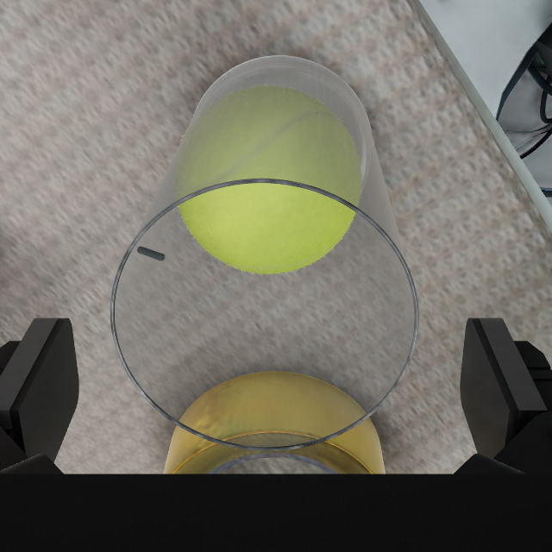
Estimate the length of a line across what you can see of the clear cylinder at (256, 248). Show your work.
Physical size ≈ 7.4 cm
Edge pixels: (153, 198), (418, 328)
Size in the image = √((418 − 153)² + (328 − 198)²) = 295 px
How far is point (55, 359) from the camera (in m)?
0.166
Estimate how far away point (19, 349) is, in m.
0.162
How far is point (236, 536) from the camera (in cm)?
2.3
